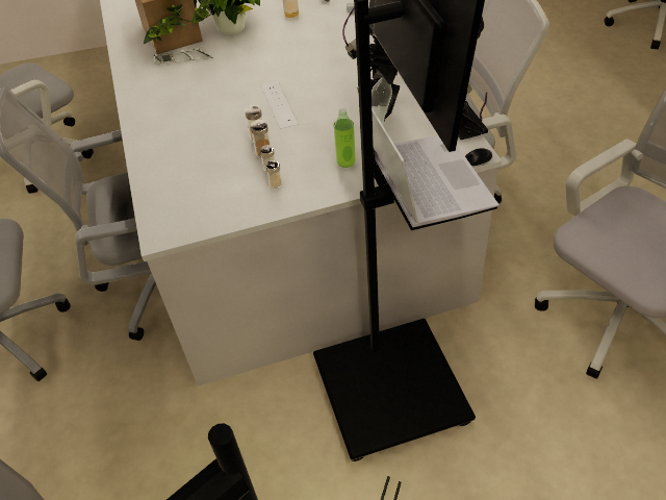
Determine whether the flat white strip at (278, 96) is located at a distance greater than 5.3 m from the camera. no
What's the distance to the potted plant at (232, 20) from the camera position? I'd say 2.75 m.
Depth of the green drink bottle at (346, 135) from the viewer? Estimated at 2.14 m.
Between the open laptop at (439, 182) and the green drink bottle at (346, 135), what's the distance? It comes to 0.35 m.
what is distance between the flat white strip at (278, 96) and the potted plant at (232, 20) I'd say 0.46 m.
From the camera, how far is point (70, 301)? It's about 2.92 m away.
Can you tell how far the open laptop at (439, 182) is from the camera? 1.98 m from the camera.
